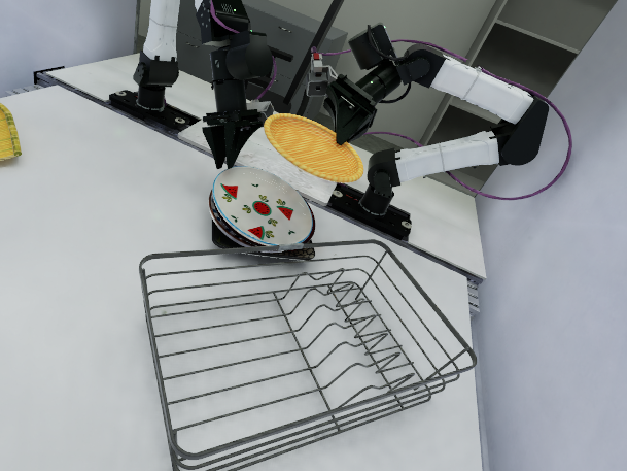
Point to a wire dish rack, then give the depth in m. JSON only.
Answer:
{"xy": [172, 436], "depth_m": 0.340}

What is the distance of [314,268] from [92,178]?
0.457m

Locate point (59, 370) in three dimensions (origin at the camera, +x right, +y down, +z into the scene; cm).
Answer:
(-29.7, 15.7, 45.4)

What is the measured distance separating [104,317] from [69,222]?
0.206 m

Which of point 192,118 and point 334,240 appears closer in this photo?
point 334,240

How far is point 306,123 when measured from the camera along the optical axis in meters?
0.693

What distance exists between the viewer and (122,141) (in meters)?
0.852

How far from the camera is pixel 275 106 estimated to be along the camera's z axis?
6.889ft

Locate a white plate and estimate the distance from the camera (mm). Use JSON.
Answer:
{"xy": [270, 221], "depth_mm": 725}

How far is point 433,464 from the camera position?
1.760 ft

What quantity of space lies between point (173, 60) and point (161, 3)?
123 millimetres

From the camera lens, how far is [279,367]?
56.2 cm

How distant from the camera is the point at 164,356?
488 mm

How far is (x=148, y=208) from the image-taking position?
71.5cm

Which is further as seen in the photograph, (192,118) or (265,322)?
(192,118)

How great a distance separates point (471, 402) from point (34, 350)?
0.610 m

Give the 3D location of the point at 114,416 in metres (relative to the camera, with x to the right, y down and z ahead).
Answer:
(-0.222, 0.201, 0.440)

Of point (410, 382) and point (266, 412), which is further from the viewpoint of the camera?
point (410, 382)

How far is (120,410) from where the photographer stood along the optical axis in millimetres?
447

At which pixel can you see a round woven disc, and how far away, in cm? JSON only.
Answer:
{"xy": [306, 138], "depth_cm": 67.1}
